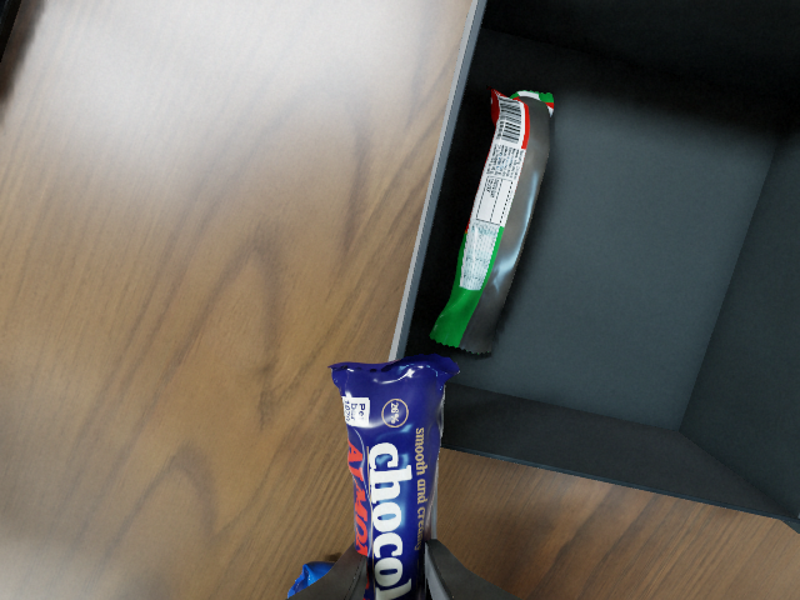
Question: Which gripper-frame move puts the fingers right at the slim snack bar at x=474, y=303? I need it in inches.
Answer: 1.5 inches to the right, 3.2 inches up, 3.1 inches forward

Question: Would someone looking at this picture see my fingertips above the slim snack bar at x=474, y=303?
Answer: no

